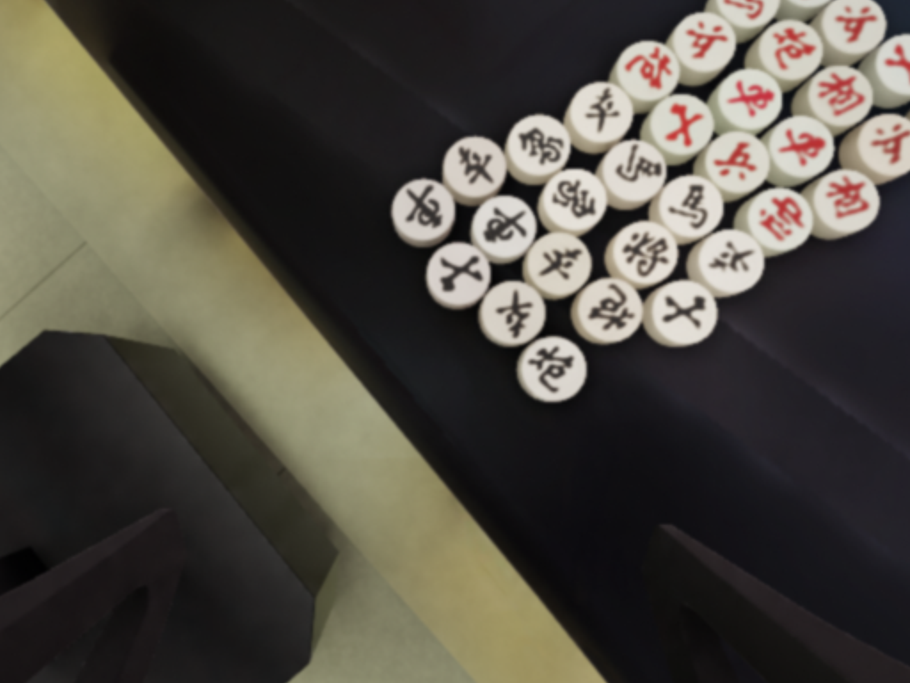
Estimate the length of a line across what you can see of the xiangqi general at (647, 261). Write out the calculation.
True span ≈ 2.6 cm
Edges: (618, 232), (664, 278)
Span in the image = √((664 − 618)² + (278 − 232)²) = 65 px
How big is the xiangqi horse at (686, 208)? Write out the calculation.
True span ≈ 2.7 cm
Edges: (664, 186), (710, 232)
Span in the image = √((710 − 664)² + (232 − 186)²) = 65 px
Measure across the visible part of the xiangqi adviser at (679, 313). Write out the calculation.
True span ≈ 2.6 cm
Edges: (679, 281), (679, 346)
Span in the image = 346 − 281 = 65 px
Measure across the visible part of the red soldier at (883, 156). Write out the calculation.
True span ≈ 2.6 cm
Edges: (866, 121), (894, 177)
Span in the image = √((894 − 866)² + (177 − 121)²) = 63 px
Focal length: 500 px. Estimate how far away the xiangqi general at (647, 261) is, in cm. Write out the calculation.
Depth = focal length × true span / span in the image = 500 × 2.6 / 65 = 20.0 cm
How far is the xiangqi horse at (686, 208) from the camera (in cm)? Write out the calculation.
Depth = focal length × true span / span in the image = 500 × 2.7 / 65 = 20.8 cm
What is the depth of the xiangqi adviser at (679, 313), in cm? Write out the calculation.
Depth = focal length × true span / span in the image = 500 × 2.6 / 65 = 20.0 cm
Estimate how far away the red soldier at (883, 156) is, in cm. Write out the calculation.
Depth = focal length × true span / span in the image = 500 × 2.6 / 63 = 20.6 cm
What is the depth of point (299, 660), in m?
0.679
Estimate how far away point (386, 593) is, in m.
0.929
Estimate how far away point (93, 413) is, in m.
0.708
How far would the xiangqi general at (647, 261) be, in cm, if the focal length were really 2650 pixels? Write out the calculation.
Depth = focal length × true span / span in the image = 2650 × 2.6 / 65 = 106.0 cm
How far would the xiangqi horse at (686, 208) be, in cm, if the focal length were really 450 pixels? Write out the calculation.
Depth = focal length × true span / span in the image = 450 × 2.7 / 65 = 18.7 cm
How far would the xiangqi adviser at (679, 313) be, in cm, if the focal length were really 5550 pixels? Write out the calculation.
Depth = focal length × true span / span in the image = 5550 × 2.6 / 65 = 222.0 cm
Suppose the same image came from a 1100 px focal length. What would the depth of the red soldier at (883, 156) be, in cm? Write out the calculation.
Depth = focal length × true span / span in the image = 1100 × 2.6 / 63 = 45.4 cm
